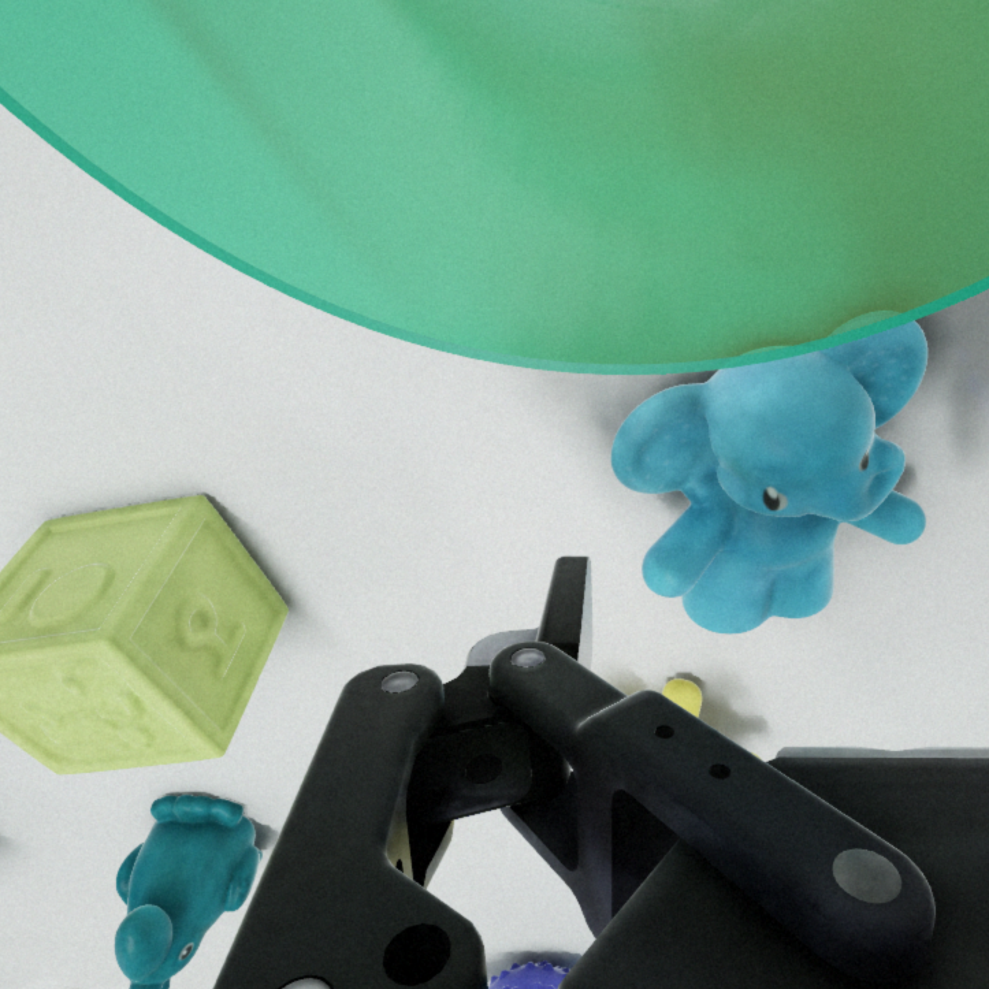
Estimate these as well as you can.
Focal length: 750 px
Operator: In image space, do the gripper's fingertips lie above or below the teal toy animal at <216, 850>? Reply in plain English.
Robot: In the picture, the gripper's fingertips are above the teal toy animal at <216, 850>.
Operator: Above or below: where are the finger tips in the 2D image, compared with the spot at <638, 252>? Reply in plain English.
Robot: The finger tips appear below the spot at <638, 252> in the 2D image.
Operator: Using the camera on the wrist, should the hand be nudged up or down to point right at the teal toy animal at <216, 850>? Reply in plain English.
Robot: The gripper should go down.
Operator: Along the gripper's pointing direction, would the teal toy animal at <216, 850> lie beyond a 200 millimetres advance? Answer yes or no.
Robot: No
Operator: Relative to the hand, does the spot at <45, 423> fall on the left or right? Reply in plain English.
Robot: From what I can see, left.
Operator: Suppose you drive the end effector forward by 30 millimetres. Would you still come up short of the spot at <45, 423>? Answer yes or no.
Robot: Yes
